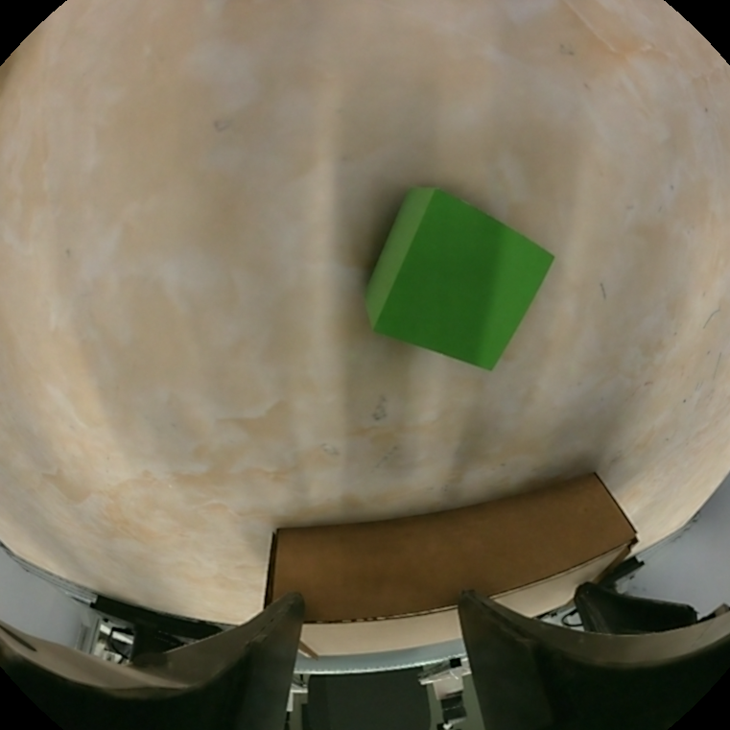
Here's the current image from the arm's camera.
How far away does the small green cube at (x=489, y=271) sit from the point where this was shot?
6.2 centimeters
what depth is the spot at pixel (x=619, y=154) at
6.7 centimeters
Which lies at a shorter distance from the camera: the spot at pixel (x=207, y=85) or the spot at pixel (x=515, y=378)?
the spot at pixel (x=207, y=85)
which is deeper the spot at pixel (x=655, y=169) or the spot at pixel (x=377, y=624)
the spot at pixel (x=377, y=624)
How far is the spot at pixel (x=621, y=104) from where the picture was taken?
5.7 centimeters
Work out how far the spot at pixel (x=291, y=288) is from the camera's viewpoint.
8.5 centimeters
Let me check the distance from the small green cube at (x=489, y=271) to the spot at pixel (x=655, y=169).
9.4 centimeters
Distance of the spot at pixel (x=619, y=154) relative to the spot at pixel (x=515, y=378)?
8.8 centimeters
